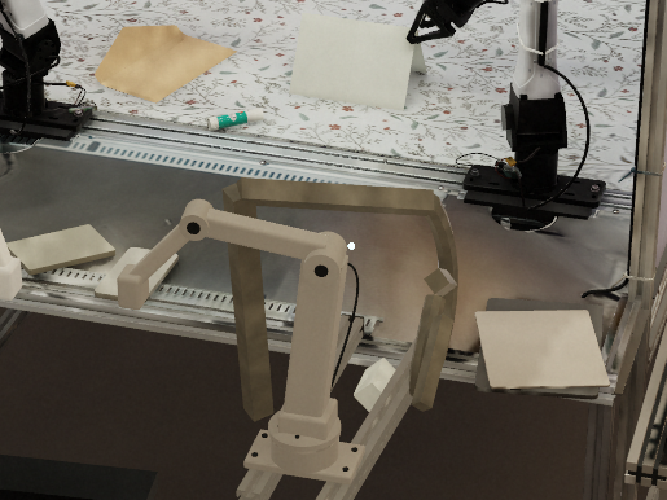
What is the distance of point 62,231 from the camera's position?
3.315m

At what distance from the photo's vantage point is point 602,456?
305.0 cm

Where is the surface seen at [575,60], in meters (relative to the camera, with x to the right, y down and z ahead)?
(0.392, -0.307, 3.814)

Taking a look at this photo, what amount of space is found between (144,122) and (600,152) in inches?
27.46

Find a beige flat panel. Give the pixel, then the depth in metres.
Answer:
(530,342), 3.055 metres

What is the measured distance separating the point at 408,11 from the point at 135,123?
1.951ft

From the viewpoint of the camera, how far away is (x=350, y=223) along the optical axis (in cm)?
335.7

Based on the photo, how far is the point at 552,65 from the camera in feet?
10.918

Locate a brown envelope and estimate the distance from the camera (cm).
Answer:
(127,61), 377.8 cm

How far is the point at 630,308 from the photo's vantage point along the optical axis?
10.367 ft

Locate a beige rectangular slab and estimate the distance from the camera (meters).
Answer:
(91,246), 3.275 meters

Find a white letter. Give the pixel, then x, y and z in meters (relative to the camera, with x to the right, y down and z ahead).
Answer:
(381, 56), at (0.075, -0.302, 3.669)

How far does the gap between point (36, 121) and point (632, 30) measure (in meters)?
1.017

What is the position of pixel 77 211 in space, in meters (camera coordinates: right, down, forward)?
(-0.369, -0.055, 3.385)

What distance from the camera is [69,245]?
3.277 metres

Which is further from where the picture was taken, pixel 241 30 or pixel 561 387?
pixel 241 30

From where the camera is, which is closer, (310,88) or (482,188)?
(482,188)

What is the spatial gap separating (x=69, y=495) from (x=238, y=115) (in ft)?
2.906

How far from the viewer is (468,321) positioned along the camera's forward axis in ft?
10.291

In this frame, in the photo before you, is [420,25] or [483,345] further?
[420,25]

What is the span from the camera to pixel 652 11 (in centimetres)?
295.0
